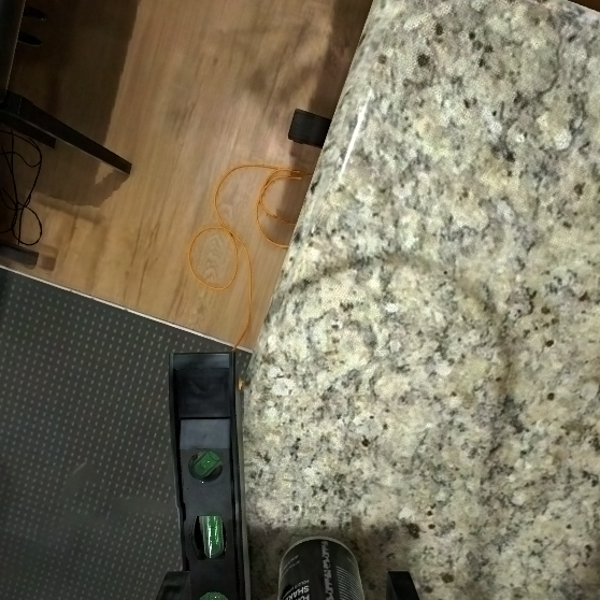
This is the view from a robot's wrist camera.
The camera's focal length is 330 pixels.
Prompt: left or right for the point at 323,325
Response: right

Prompt: To reach the point at 408,336, how far do I go left or right, up or down, forward or back?
Response: right: 7.2 cm, up: 6.6 cm, forward: 9.2 cm

Prompt: teleop check: sideways distance from claw to the point at 489,373?
Response: right: 12.2 cm

Prompt: Would the point at 323,325 remain out ahead of the end effector after it moves 20 cm forward? Return a boolean.
Response: false

